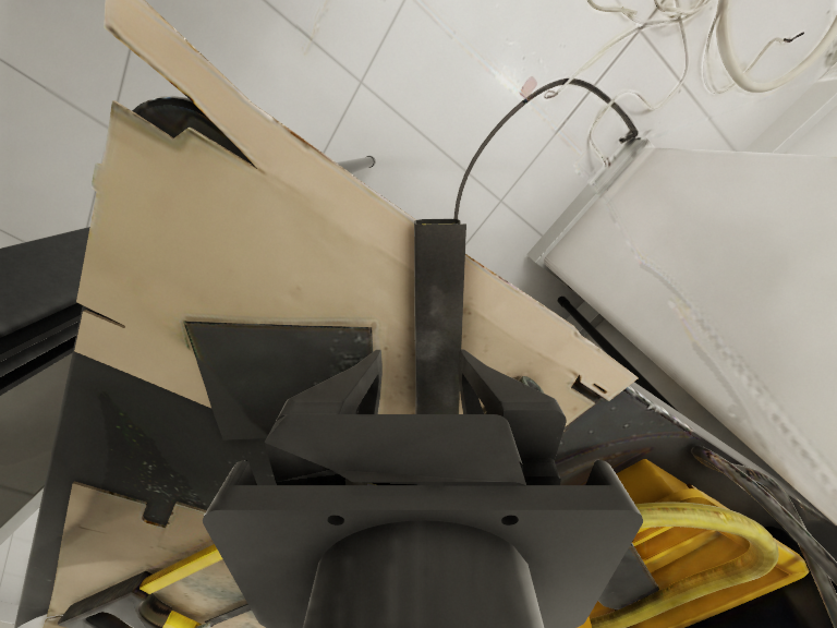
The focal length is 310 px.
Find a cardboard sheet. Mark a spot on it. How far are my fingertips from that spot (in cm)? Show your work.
Where the fingertips would meet: at (420, 359), depth ~ 17.5 cm
Cardboard sheet: at (294, 214), depth ~ 16.5 cm
Forward = object depth - fingertip depth = 16.5 - 17.5 = -1.0 cm
Right of the fingertips ~ -6.6 cm
Down from the fingertips ~ -7.8 cm
Straight-line distance = sqrt(forward**2 + right**2 + down**2) = sqrt((-1.0)**2 + (-6.6)**2 + (-7.8)**2) = 10.3 cm
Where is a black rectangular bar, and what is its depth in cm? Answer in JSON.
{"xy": [439, 236], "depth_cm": 15.5}
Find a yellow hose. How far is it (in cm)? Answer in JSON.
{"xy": [760, 560], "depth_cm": 22.7}
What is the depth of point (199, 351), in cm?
20.3
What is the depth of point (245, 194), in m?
0.160
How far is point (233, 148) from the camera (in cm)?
15.3
